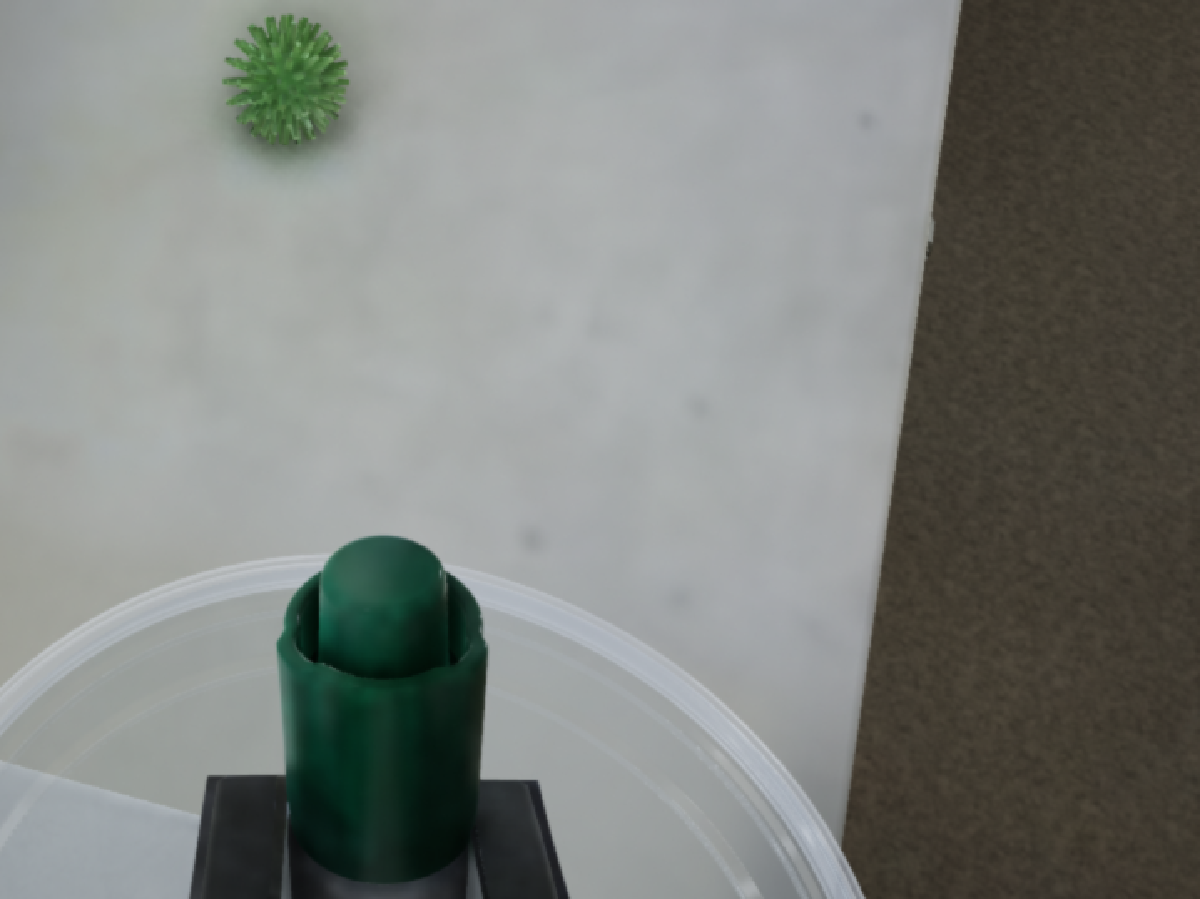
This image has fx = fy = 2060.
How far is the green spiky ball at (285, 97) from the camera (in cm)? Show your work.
Physical size ≈ 3.9 cm
Edge pixels: (285, 15), (285, 145)
Size in pixels = 145 − 15 = 130 px
Distance = focal length × physical size / size in pixels = 2060 × 3.9 / 130 = 61.8 cm
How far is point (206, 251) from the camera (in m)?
0.63
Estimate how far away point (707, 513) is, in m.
0.61
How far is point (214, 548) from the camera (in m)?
0.58
